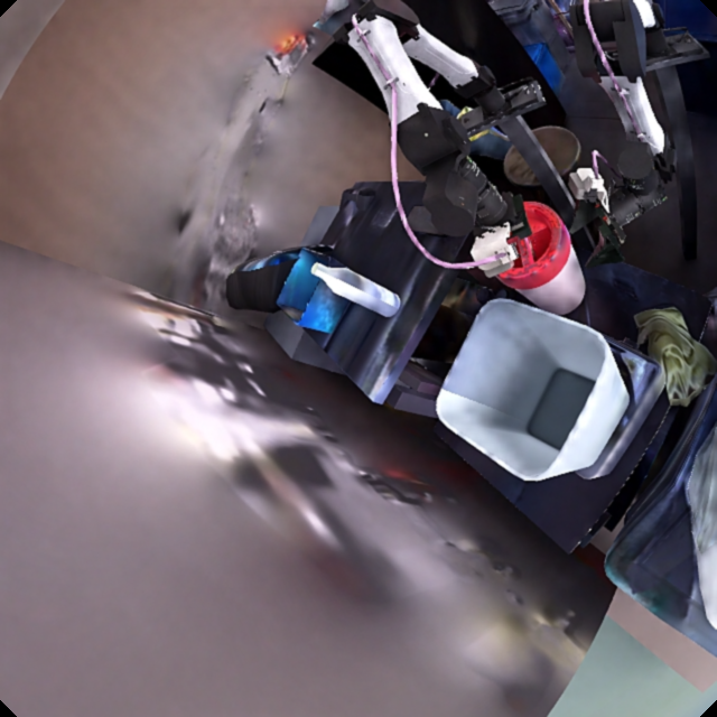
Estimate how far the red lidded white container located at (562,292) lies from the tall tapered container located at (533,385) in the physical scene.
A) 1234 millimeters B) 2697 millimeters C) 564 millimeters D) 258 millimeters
D
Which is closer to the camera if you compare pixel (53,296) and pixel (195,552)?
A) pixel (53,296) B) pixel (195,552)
B
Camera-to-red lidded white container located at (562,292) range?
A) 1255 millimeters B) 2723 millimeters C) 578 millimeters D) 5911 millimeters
C
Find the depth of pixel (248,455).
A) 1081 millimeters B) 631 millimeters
B
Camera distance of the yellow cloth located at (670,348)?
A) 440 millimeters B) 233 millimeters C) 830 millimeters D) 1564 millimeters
A
